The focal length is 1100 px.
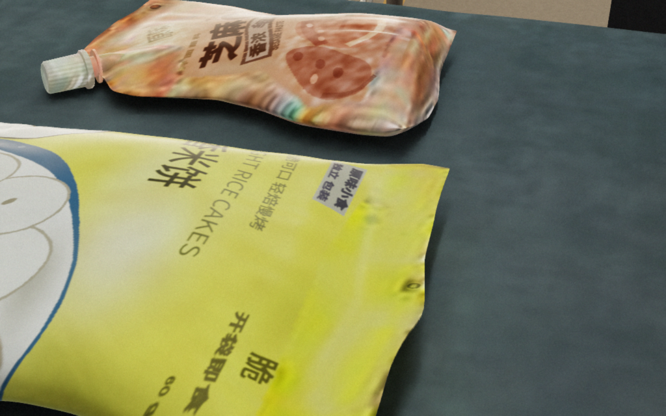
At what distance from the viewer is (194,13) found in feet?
1.94

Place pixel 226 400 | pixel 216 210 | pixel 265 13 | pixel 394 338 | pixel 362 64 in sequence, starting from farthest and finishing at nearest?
1. pixel 265 13
2. pixel 362 64
3. pixel 216 210
4. pixel 394 338
5. pixel 226 400

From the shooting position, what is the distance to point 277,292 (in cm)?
36.0

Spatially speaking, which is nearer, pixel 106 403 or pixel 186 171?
pixel 106 403

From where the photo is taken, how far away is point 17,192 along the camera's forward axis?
0.38m

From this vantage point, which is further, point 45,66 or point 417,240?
point 45,66

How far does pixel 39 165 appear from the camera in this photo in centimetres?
40.1

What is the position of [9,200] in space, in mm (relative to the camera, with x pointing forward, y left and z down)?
(380, 112, -3)

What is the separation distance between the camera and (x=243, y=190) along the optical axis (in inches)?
15.81

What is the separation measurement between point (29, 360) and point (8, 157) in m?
0.10

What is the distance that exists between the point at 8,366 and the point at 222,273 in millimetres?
73

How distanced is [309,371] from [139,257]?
69 mm

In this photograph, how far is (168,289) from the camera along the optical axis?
0.35m

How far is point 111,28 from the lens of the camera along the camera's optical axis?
59.2 cm

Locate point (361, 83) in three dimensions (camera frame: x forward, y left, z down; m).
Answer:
(0.500, -0.013, -0.057)

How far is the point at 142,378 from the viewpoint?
1.075 ft

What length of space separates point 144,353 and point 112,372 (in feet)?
0.04

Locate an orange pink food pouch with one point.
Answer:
(199,47)
